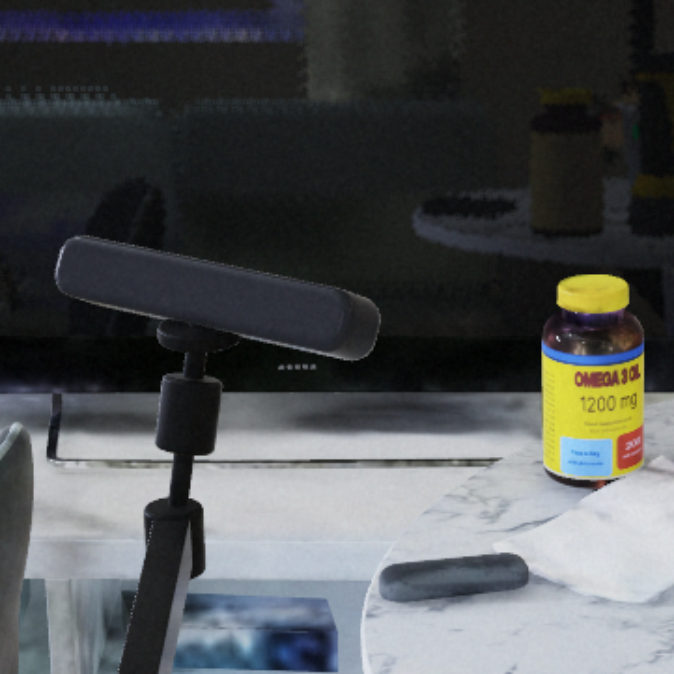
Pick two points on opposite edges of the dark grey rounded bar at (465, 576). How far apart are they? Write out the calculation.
Actual size ≈ 11.2 cm
Opposite edges: (377, 585), (528, 570)
Apparent size = √((528 - 377)² + (585 - 570)²) = 152 px
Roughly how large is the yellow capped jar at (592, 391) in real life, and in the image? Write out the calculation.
Actual size ≈ 14.1 cm
Opposite edges: (592, 313), (592, 488)
Apparent size = 488 - 313 = 175 px
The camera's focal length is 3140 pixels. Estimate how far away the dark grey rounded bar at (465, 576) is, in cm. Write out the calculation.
Depth = focal length × actual size / apparent size = 3140 × 11.2 / 152 = 231.4 cm
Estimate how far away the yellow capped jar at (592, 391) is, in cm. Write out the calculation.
Depth = focal length × actual size / apparent size = 3140 × 14.1 / 175 = 253.0 cm
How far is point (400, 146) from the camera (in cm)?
293.7
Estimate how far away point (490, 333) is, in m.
2.99
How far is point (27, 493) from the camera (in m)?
2.48
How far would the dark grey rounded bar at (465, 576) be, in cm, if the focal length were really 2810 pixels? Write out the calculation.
Depth = focal length × actual size / apparent size = 2810 × 11.2 / 152 = 207.1 cm
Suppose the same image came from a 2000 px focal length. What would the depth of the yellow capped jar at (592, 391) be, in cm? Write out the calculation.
Depth = focal length × actual size / apparent size = 2000 × 14.1 / 175 = 161.1 cm
